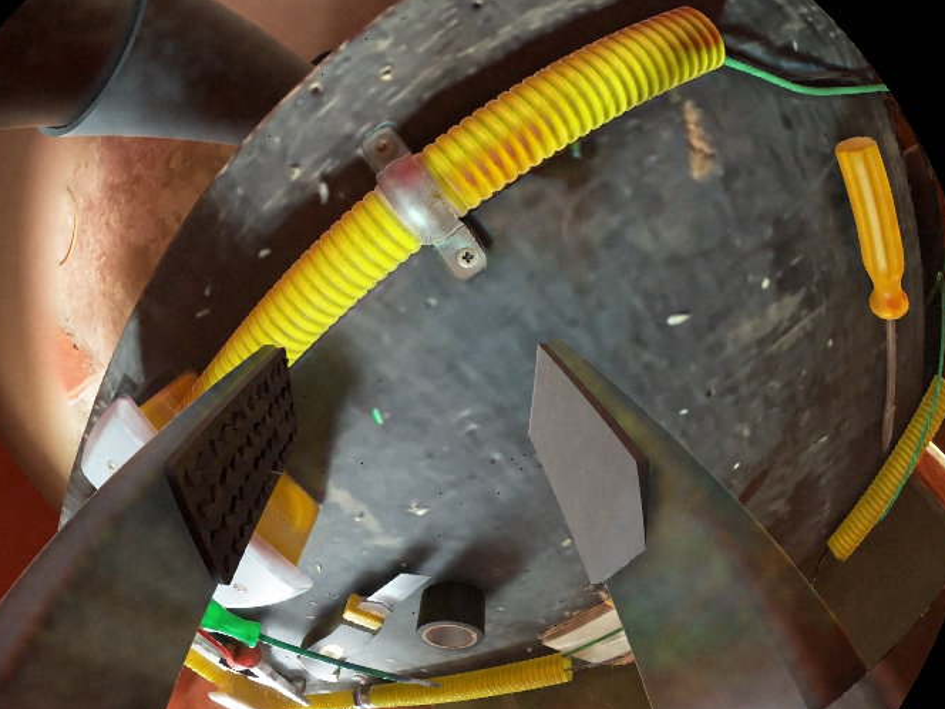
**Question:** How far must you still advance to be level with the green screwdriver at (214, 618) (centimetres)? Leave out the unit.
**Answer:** 4.9

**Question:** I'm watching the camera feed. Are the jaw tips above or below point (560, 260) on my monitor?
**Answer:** Below

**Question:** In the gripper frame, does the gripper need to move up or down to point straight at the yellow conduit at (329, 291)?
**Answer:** up

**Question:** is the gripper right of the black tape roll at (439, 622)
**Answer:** Nope

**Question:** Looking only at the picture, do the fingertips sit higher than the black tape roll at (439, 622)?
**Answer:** Yep

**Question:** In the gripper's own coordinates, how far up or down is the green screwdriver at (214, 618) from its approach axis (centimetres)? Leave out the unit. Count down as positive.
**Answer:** +19.9

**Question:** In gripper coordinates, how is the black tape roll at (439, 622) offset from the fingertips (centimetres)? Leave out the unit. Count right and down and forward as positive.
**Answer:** +1.2, +15.1, +3.3

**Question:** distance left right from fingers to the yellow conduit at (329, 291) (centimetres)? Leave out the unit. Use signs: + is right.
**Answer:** -2.5

